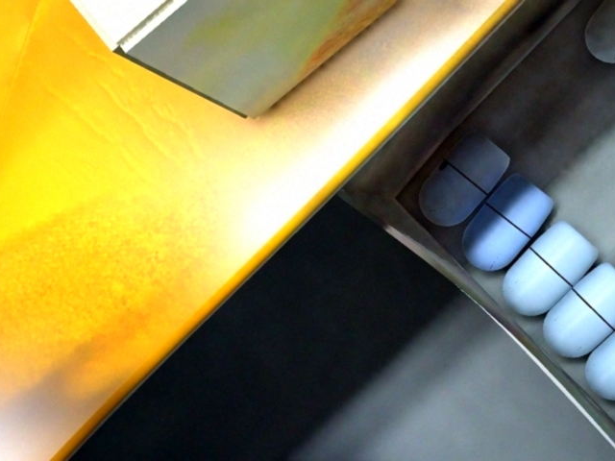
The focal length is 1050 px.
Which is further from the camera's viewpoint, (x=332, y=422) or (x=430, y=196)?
(x=332, y=422)

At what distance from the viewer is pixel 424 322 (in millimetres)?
1447

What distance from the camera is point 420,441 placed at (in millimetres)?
1449

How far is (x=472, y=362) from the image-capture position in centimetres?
143.4

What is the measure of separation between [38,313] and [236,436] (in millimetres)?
725

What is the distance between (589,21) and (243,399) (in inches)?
27.41

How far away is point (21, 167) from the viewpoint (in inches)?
32.49

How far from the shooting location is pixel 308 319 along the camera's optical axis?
148.0 cm

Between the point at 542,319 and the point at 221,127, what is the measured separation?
0.64 meters

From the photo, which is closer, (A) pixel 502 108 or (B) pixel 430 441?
(A) pixel 502 108

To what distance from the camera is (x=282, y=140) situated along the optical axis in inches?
30.79

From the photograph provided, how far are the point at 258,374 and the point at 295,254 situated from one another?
0.18 meters

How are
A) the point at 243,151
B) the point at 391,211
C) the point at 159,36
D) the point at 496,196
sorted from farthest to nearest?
the point at 496,196 > the point at 391,211 > the point at 243,151 > the point at 159,36

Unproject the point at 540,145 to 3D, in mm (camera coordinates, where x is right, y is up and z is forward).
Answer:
(286, 104, 1290)

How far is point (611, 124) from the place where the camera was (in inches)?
50.30

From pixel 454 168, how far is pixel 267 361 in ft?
1.39

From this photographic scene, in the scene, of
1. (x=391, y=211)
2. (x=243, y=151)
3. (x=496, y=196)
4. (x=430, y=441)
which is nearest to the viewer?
(x=243, y=151)

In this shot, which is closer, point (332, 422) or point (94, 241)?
point (94, 241)

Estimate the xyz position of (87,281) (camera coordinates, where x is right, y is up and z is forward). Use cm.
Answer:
(-17.0, -4.0, 81.4)

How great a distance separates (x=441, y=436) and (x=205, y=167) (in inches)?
30.43

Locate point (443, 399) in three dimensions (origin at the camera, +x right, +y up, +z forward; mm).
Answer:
(186, -231, 1442)

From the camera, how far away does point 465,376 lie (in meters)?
1.44

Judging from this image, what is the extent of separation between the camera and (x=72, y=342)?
81.7 centimetres
